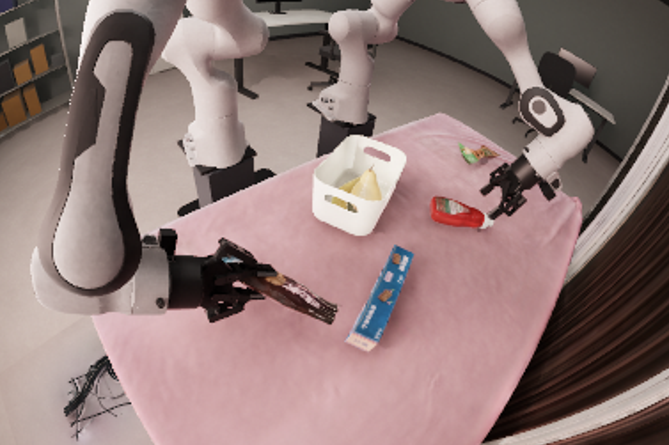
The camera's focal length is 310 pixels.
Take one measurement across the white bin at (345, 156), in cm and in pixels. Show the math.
Actual size ≈ 16.9 cm
Opposite edges: (318, 166), (390, 198)
Apparent size = √((390 − 318)² + (198 − 166)²) = 79 px
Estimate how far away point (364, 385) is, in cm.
46.5
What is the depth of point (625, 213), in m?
0.491
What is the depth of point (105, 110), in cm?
19.1
